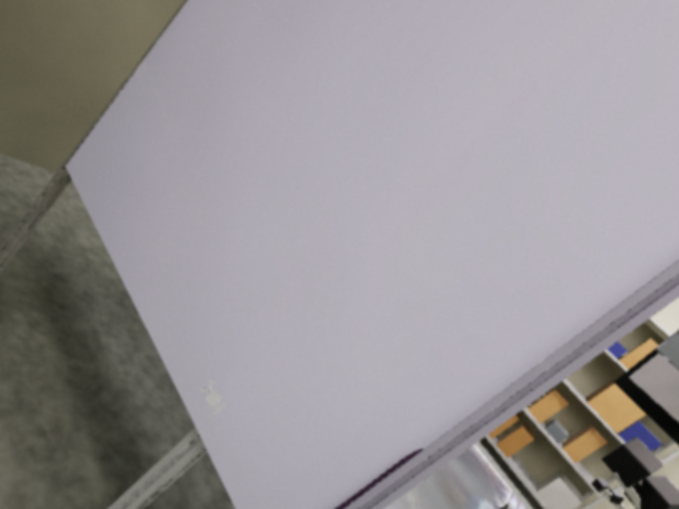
Checking the spot at pixel (87, 333) against the spot at pixel (606, 323), the one with less depth is the spot at pixel (606, 323).
The camera sees the spot at pixel (308, 230) at a depth of 80.0 cm.
Of the spot at pixel (85, 415) and the spot at pixel (639, 499), the more remote from the camera is the spot at pixel (85, 415).
The depth at the spot at pixel (466, 305) is 67.0 cm.
